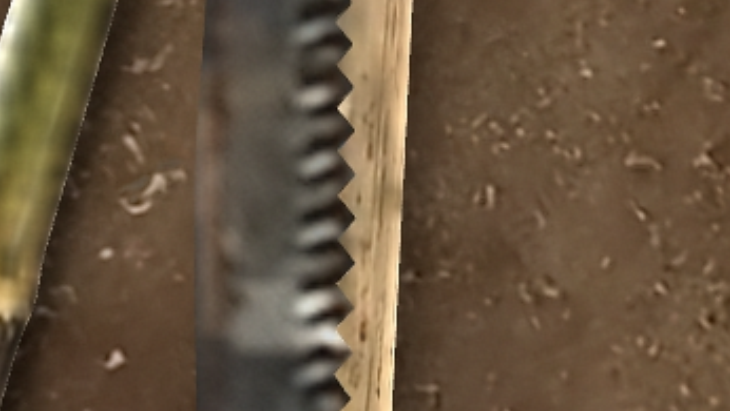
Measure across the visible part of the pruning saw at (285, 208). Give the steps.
Real span ≈ 1.9 cm
Opposite edges: (194, 207), (349, 209)
Span in pixels = √((349 − 194)² + (209 − 207)²) = 155 px
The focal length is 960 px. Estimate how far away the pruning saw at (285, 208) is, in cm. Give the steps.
Depth = focal length × real span / span in pixels = 960 × 1.9 / 155 = 11.8 cm
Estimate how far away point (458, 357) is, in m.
0.250
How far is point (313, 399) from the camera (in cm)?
11.4
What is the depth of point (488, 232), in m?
0.259
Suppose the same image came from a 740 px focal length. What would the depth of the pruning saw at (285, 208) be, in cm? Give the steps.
Depth = focal length × real span / span in pixels = 740 × 1.9 / 155 = 9.1 cm
